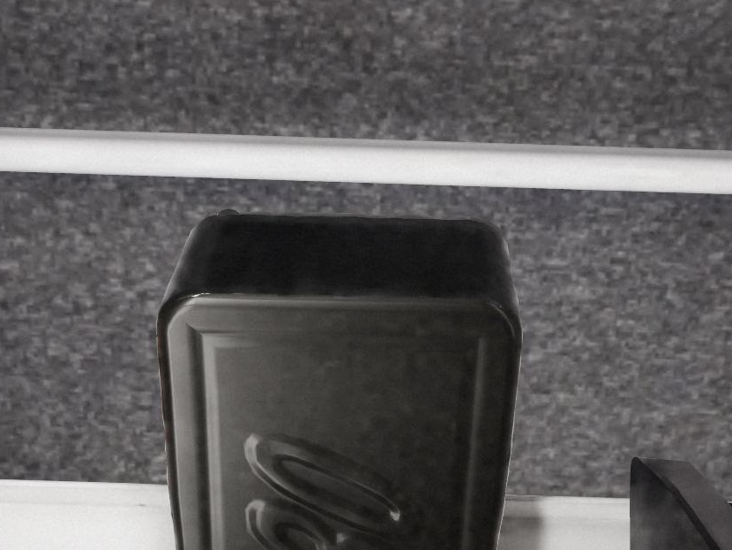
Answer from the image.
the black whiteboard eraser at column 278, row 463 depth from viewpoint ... 140 mm.
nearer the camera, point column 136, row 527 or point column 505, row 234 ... Point column 136, row 527.
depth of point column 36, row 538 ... 193 mm.
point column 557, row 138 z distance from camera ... 941 mm.
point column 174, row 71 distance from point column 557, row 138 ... 373 mm.
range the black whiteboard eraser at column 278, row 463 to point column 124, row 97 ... 849 mm.
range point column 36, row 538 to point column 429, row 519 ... 90 mm.
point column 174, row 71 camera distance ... 928 mm.
